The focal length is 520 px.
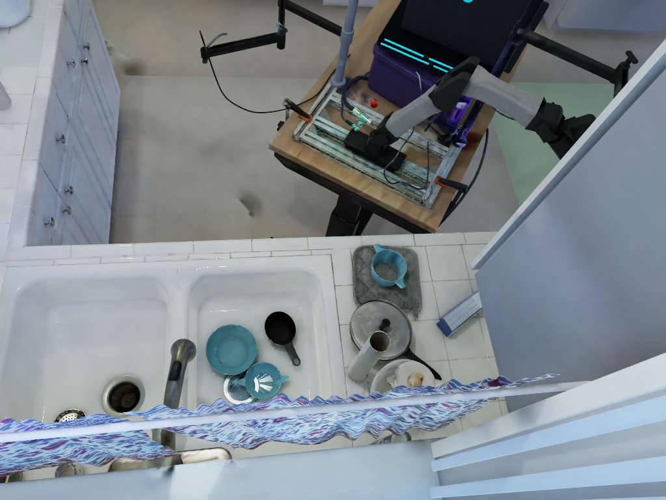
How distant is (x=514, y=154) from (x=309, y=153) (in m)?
1.677

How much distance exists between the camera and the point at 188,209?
2488 millimetres

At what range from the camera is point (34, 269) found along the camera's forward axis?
1320mm

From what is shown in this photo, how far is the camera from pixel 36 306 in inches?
54.25

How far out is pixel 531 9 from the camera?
4.131 ft

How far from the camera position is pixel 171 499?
0.806 meters

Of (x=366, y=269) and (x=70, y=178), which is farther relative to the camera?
(x=70, y=178)

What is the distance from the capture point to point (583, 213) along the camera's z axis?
0.628 metres

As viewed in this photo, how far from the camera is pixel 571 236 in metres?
0.652

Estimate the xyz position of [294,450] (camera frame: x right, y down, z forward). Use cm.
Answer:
(-8.9, 46.6, 120.6)

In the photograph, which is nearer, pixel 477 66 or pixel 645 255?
pixel 645 255

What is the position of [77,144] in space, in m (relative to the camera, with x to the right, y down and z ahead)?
(-0.927, -0.381, 1.878)

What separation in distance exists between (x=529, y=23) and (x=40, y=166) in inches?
54.40

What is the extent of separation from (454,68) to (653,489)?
1123mm

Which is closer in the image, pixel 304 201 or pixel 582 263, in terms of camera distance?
pixel 582 263

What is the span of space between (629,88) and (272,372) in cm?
115.8

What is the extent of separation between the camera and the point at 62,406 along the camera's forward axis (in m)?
1.366
